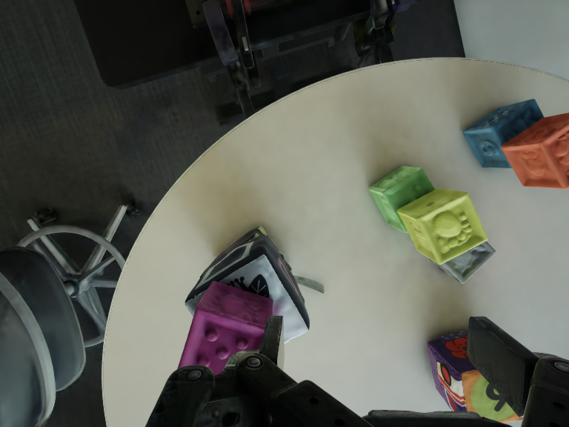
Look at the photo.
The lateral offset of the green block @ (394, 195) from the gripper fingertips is 2.8 in right.
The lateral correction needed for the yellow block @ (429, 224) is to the right.
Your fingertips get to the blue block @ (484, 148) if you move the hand 7.4 in right, 4.1 in up and 9.8 in forward.
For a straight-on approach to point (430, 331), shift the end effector 5.7 in right and 5.6 in down.
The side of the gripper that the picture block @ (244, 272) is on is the left.
